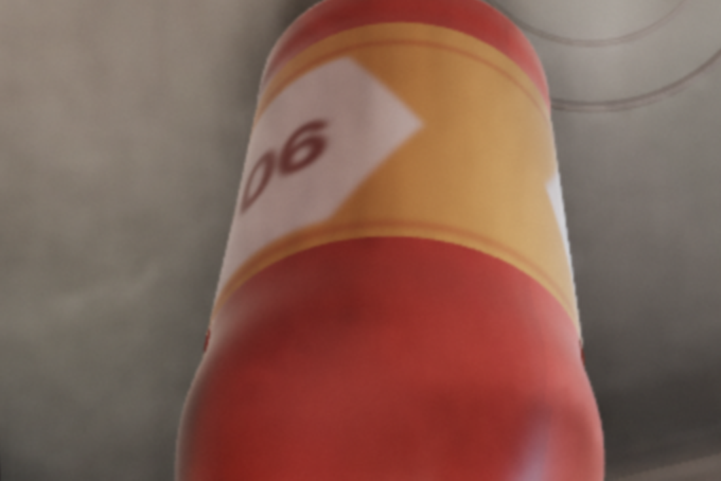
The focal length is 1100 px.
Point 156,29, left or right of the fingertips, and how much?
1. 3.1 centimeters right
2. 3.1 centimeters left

2.

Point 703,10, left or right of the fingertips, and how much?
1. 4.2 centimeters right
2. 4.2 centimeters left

1.

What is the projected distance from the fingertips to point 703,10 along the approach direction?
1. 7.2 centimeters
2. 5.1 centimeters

1.

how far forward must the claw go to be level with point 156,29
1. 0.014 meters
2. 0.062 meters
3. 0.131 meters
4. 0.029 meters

2.

